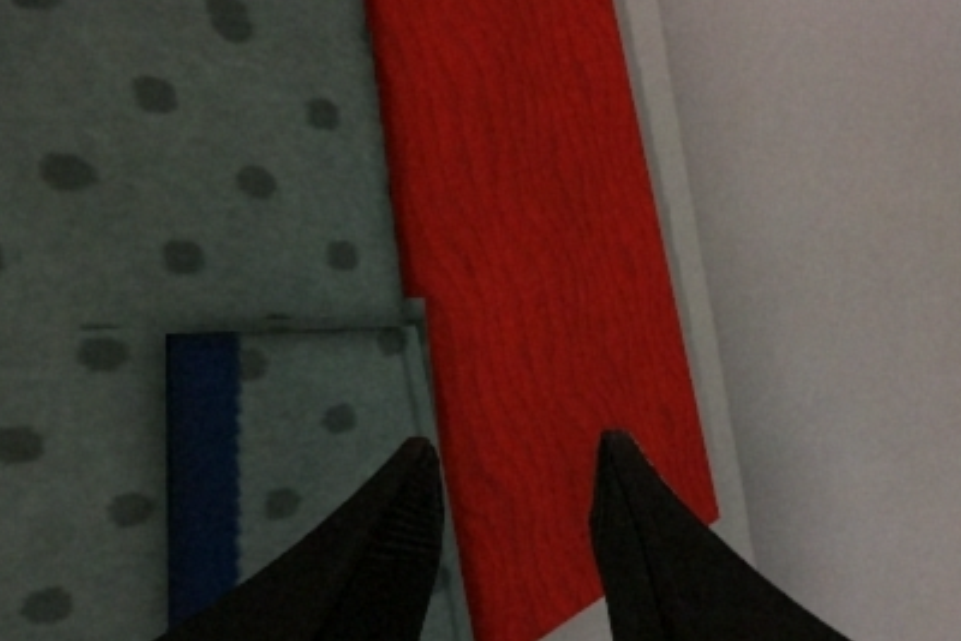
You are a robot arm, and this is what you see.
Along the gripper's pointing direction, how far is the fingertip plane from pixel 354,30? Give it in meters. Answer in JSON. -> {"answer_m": 0.092}
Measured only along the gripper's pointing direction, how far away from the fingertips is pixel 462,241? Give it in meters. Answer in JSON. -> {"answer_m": 0.088}
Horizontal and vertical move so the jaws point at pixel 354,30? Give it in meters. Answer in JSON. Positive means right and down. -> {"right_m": -0.045, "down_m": -0.078}
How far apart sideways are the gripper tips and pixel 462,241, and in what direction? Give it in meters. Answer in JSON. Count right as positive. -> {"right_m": -0.021}
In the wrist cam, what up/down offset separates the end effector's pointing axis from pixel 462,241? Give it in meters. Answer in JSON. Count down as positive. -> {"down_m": -0.023}
